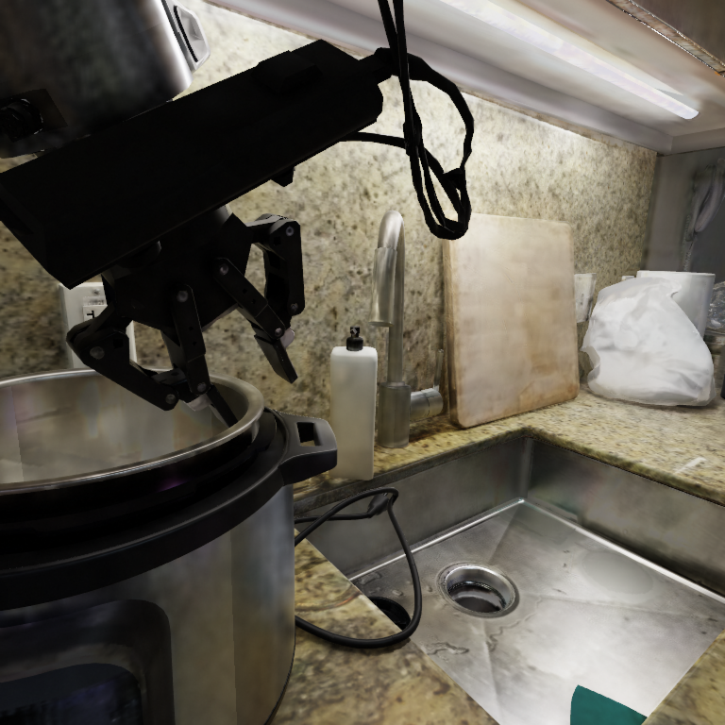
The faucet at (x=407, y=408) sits 0.756 m from the camera.
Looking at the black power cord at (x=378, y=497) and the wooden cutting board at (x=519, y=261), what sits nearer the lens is the black power cord.
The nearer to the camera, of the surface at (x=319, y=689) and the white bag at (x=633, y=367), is the surface at (x=319, y=689).
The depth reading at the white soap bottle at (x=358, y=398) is 0.630 m.
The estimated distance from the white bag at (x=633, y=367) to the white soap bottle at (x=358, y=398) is 0.689 m.
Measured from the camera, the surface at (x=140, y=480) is 0.210 m away.
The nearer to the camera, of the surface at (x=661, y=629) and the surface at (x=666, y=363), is the surface at (x=661, y=629).
